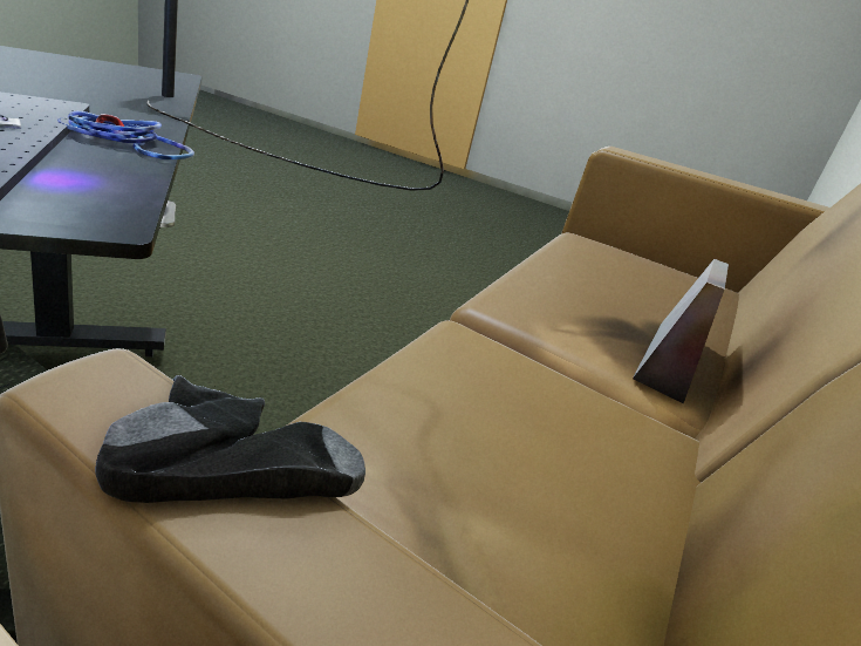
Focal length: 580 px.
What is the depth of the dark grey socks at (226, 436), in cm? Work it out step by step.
Real span ≈ 15.1 cm
Edges: (104, 440), (338, 434)
Span in the image = √((338 − 104)² + (440 − 434)²) = 234 px
Depth = focal length × real span ÷ span in the image = 580 × 15.1 ÷ 234 = 37.4 cm
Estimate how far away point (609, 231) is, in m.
1.665
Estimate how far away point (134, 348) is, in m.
1.550
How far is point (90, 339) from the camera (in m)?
1.514
